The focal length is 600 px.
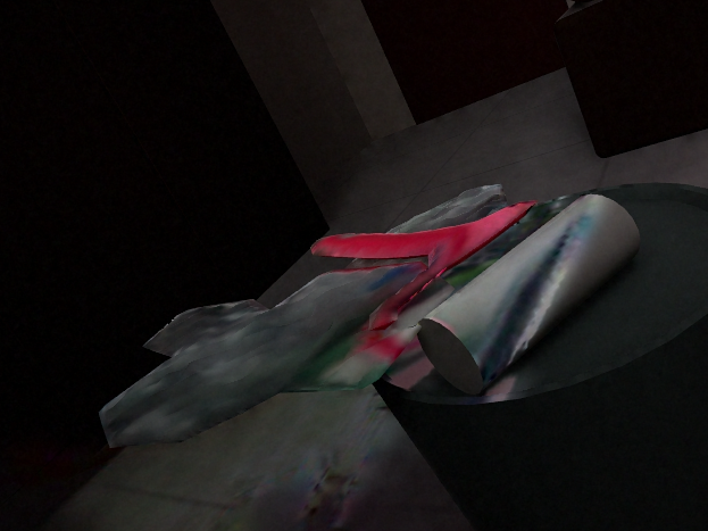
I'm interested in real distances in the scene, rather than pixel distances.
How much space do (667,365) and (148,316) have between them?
4.206ft

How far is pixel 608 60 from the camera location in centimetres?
126.6

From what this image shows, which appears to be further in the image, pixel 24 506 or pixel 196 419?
pixel 24 506

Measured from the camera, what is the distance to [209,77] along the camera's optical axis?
166.6 centimetres

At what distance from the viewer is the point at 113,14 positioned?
4.777ft

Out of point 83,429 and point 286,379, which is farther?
point 83,429

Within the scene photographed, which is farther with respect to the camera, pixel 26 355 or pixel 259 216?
pixel 259 216

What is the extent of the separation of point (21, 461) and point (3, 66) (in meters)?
0.783

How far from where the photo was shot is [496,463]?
0.916ft

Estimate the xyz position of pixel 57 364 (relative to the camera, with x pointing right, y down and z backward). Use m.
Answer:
(-0.591, 0.197, -1.194)

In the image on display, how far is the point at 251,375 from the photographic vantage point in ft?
1.058

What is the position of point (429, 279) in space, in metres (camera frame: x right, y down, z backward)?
(0.039, 0.007, -0.307)

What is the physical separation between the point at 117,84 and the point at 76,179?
27.7cm

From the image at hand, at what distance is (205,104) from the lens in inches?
64.34

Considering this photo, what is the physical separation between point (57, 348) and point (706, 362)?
121.2cm

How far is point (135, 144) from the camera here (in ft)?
4.709

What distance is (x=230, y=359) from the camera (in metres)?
0.355

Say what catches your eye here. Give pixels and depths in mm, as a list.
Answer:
- roller (465, 329): 256 mm
